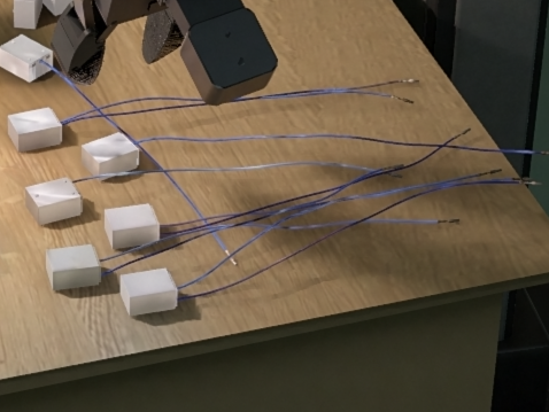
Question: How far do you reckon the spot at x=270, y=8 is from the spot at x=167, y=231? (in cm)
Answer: I'd say 29 cm.

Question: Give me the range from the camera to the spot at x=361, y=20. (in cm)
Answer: 225 cm, roughly.

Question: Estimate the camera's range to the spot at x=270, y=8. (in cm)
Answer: Looks like 226 cm.

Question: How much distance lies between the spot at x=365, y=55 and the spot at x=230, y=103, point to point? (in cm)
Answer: The distance is about 12 cm.

